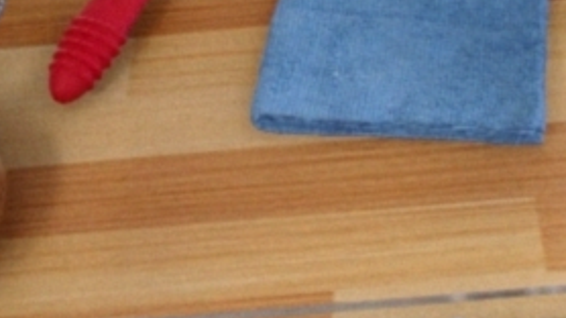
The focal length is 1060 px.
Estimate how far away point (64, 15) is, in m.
0.421
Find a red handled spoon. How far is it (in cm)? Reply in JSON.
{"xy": [78, 70], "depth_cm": 38.6}
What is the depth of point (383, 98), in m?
0.375
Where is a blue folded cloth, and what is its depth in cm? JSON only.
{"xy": [385, 62], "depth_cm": 38.5}
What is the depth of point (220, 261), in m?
0.348
